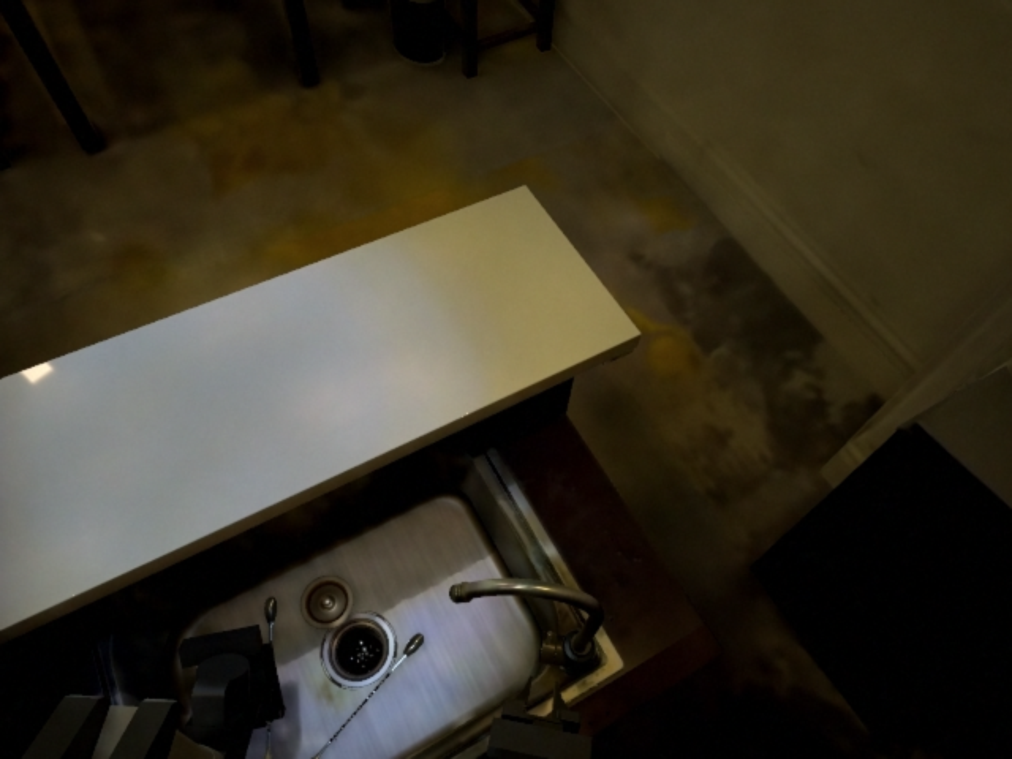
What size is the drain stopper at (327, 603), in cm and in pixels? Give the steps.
Actual size ≈ 7.9 cm
Edge pixels: (327, 575), (327, 628)
Apparent size = 628 - 575 = 53 px
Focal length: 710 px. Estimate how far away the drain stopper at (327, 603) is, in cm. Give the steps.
Depth = focal length * actual size / apparent size = 710 * 7.9 / 53 = 105.8 cm
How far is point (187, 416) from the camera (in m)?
0.817
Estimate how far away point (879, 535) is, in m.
1.287
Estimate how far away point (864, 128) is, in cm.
174.8
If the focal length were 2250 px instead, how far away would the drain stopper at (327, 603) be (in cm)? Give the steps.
Depth = focal length * actual size / apparent size = 2250 * 7.9 / 53 = 335.4 cm
